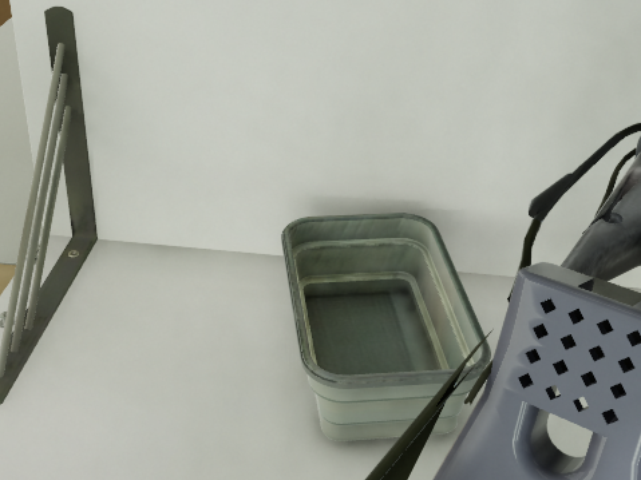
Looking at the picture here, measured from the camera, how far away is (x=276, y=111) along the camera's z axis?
645 mm

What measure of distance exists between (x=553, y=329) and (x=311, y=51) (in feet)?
1.30

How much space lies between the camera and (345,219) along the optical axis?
0.65m

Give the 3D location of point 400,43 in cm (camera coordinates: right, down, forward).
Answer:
(5.4, -13.1, 60.7)

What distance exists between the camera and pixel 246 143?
0.66 m

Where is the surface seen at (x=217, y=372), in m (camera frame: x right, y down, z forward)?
(-0.067, 0.085, 0.599)

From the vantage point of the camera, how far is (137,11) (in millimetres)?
615

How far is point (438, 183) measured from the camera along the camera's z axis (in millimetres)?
662

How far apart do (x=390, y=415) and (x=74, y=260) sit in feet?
0.94

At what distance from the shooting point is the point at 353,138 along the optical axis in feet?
2.13

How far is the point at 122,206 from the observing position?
704 millimetres

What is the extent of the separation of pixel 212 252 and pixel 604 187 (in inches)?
11.64

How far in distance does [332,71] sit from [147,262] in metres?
0.21

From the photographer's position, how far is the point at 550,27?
23.20 inches

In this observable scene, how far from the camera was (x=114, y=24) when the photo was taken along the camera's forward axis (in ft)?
2.04

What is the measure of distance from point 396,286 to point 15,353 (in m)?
0.27

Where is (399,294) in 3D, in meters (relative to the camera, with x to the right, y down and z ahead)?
(0.057, 0.039, 0.672)

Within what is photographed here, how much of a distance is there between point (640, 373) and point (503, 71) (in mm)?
394
